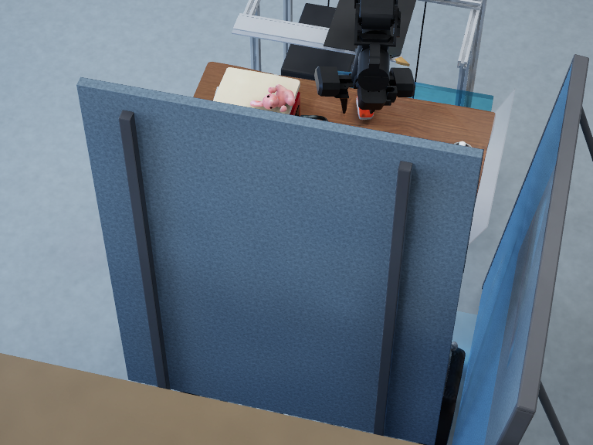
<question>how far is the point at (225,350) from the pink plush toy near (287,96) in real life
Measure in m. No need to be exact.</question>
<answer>I get 0.6 m.</answer>
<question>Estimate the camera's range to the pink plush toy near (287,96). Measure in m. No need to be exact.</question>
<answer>Depth: 2.4 m.</answer>
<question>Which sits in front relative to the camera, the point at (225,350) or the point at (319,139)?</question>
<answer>The point at (319,139) sits closer.</answer>
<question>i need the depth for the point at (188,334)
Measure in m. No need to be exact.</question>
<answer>Looks like 2.7 m.</answer>
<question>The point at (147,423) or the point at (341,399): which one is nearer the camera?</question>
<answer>The point at (147,423), it seems.</answer>
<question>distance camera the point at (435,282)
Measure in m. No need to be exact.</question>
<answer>About 2.4 m.</answer>
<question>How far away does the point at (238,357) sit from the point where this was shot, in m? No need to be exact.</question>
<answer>It's about 2.7 m away.</answer>
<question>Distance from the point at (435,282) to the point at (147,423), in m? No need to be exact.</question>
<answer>About 0.6 m apart.</answer>
